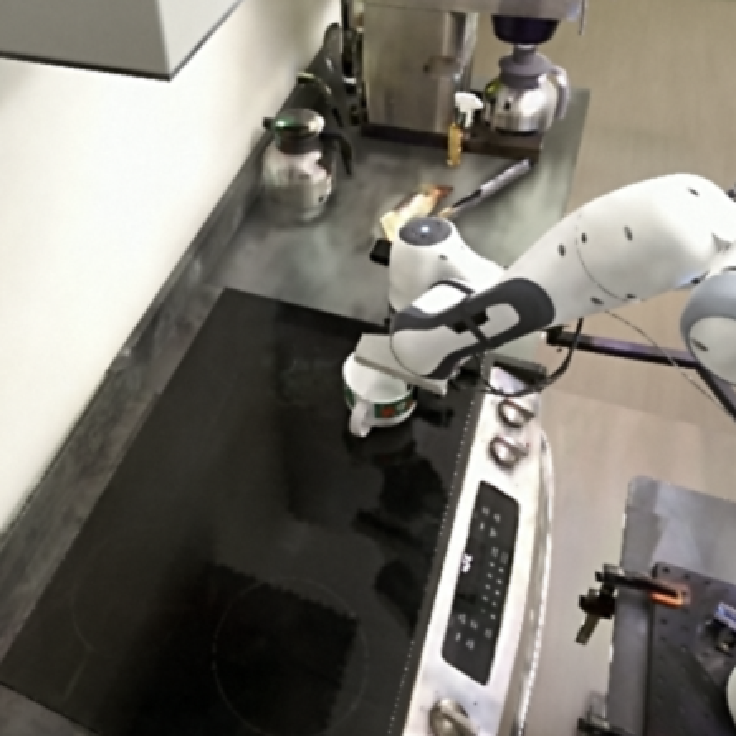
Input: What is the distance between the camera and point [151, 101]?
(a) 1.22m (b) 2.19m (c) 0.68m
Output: (a)
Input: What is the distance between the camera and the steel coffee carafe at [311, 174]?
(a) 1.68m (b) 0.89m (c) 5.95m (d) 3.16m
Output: (a)
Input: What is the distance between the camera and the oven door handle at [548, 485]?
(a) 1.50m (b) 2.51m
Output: (a)
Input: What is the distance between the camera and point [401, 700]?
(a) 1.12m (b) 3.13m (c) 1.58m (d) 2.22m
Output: (a)
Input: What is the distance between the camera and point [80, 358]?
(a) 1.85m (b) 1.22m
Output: (b)
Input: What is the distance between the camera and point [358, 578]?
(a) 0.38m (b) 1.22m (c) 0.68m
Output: (b)
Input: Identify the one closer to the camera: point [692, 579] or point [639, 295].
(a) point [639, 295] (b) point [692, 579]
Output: (a)
